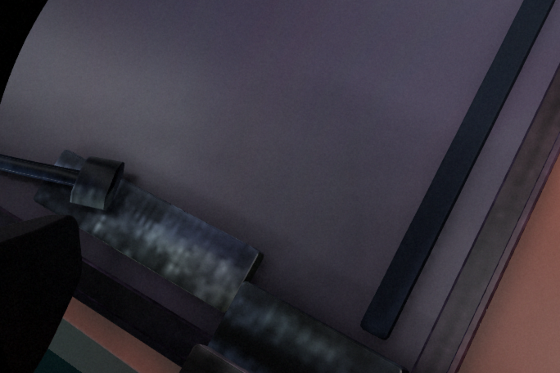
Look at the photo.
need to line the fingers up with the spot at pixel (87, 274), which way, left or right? left
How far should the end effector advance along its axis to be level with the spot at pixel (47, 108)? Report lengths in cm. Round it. 4 centimeters
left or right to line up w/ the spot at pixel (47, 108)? left
